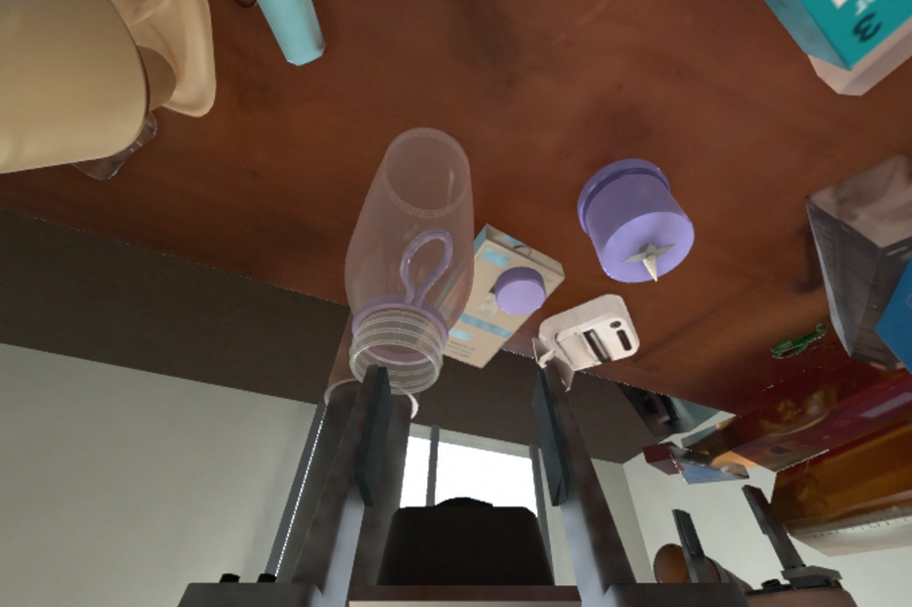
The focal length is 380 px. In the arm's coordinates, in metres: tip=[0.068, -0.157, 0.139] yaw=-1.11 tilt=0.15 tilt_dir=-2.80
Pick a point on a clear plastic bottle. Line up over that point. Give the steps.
Clear plastic bottle: pixel (403, 266)
Going straight down, the gripper lands at: (466, 142)
Error right in the image ≈ -0.027 m
Error up in the image ≈ 0.020 m (as if seen from straight overhead; perspective puts the point's pixel below the landing spot)
Image right, in the arm's axes = (cos(yaw), sin(yaw)) = (cos(-1.11), sin(-1.11)) = (0.445, -0.896)
Image up, in the arm's axes = (-sin(yaw), cos(yaw)) = (0.896, 0.445)
Move = error right · image right + error up · image up = -0.027 · (0.445, -0.896) + 0.020 · (0.896, 0.445) = (0.006, 0.033) m
New position = tip + move = (0.068, -0.157) + (0.006, 0.033) = (0.074, -0.124) m
Length of the move = √(0.006² + 0.033²) = 0.034 m
Lined up before moving (within 0.02 m)? 0.034 ≥ 0.02, so no
